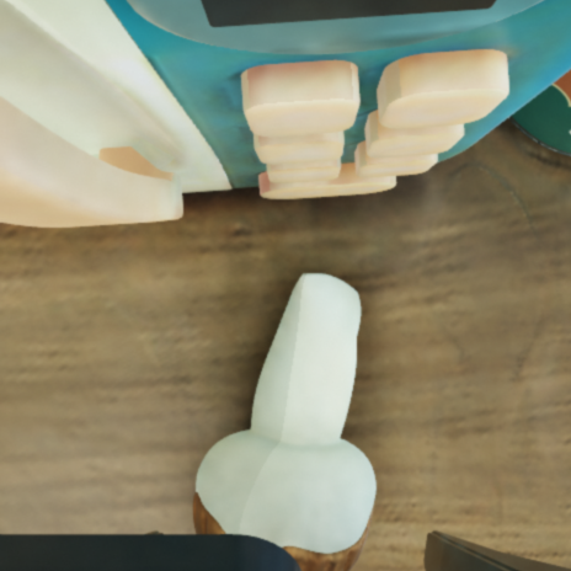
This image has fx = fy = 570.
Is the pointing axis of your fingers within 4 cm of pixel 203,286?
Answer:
No.
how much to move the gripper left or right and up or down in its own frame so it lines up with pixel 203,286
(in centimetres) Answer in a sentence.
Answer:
It's 2.9 cm left and 5.2 cm up.
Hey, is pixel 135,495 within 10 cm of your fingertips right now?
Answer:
Yes.
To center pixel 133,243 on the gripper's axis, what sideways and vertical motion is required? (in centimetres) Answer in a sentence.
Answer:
I'd say 5.0 cm left and 6.4 cm up.
